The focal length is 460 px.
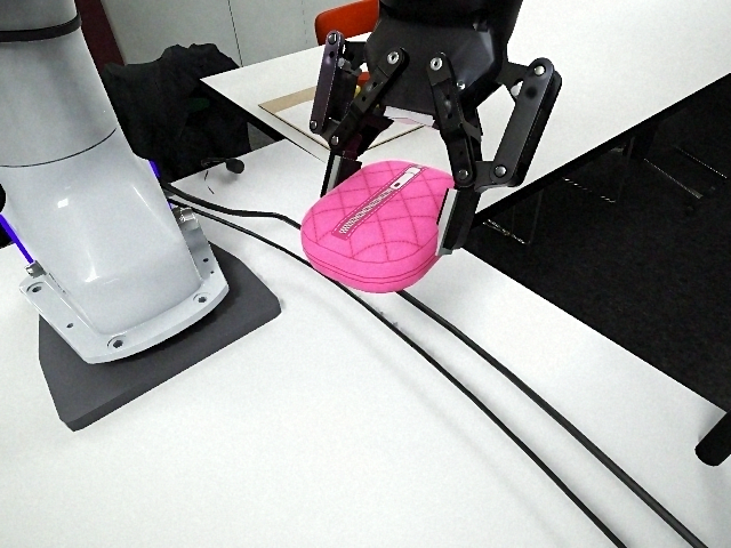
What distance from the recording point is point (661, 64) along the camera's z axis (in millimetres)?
994

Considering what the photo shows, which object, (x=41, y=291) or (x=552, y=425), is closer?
(x=552, y=425)

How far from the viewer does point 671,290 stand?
1508mm

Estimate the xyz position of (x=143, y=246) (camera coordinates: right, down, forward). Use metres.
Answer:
(-0.193, -0.024, 0.405)

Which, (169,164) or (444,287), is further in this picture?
(169,164)

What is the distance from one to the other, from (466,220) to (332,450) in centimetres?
22.1

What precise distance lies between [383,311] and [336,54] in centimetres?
26.5

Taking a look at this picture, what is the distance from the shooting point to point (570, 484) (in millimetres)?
342

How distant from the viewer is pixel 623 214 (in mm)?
1818

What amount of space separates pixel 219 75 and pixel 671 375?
4.572 ft

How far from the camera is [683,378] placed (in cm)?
126.6

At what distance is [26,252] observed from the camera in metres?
0.458

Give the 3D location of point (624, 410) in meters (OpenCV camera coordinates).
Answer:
(0.214, 0.113, 0.384)

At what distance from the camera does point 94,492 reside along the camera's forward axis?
352 millimetres

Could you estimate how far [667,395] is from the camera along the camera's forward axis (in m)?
0.393

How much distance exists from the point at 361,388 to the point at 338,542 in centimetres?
12.4

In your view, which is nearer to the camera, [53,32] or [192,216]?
[53,32]

